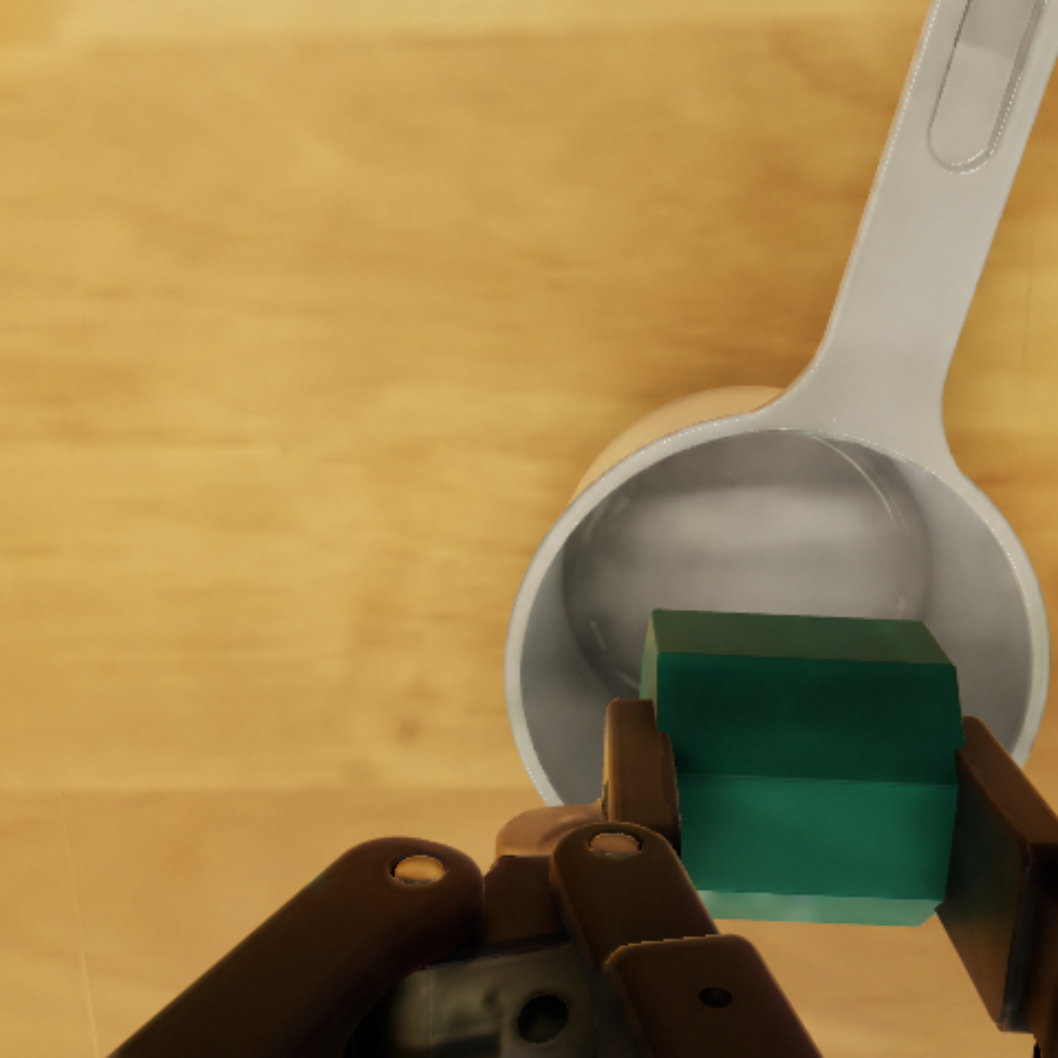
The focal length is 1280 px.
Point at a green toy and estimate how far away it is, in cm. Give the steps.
Location: (849, 774)
Edges: (793, 921), (806, 615)
Span in pixels = √((806 − 793)² + (921 − 615)²) = 306 px
Physical span ≈ 3.9 cm
Depth = focal length × physical span / span in pixels = 1280 × 3.9 / 306 = 16.3 cm
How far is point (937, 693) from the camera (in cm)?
15.7
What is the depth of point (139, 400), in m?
0.255
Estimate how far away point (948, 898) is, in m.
0.154
